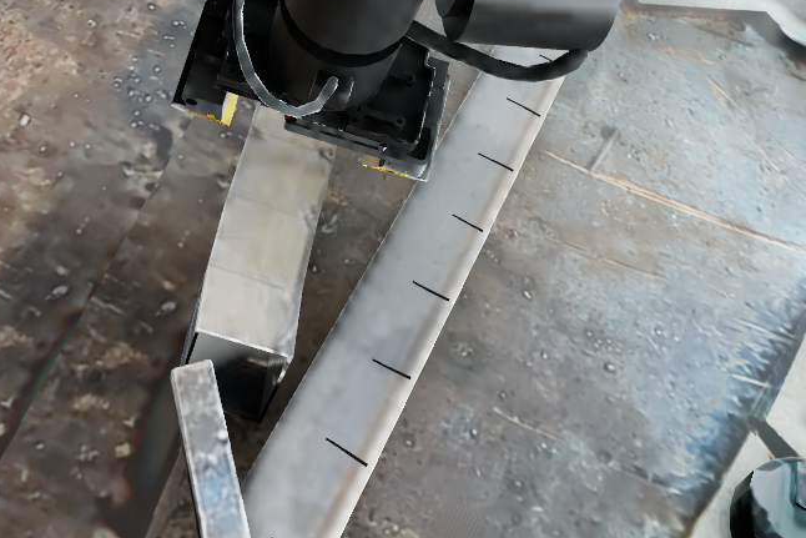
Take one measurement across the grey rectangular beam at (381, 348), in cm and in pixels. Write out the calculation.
Physical size ~ 4.6 cm
Edges: (334, 325), (421, 368)
Size in the image = sqrt((421 - 334)**2 + (368 - 325)**2) = 97 px
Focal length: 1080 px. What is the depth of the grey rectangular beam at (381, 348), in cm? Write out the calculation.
Depth = focal length * physical size / size in the image = 1080 * 4.6 / 97 = 51.2 cm
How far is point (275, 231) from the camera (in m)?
0.524
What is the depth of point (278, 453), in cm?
47.2
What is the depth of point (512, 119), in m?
0.637
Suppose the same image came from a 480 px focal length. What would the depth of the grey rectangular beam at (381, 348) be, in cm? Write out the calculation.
Depth = focal length * physical size / size in the image = 480 * 4.6 / 97 = 22.8 cm
